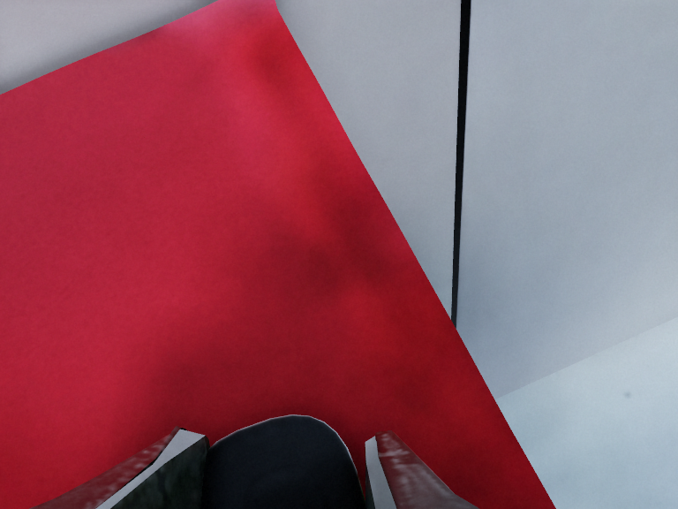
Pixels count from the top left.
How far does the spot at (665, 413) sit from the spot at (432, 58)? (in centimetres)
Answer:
57.7 cm
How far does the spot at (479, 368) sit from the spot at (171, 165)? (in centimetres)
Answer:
43.8 cm
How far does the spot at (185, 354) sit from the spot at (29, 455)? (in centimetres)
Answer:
3.7 cm
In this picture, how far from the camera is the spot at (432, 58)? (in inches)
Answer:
10.5 in
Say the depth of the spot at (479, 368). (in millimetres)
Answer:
584 mm
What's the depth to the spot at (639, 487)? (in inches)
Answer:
27.3 in
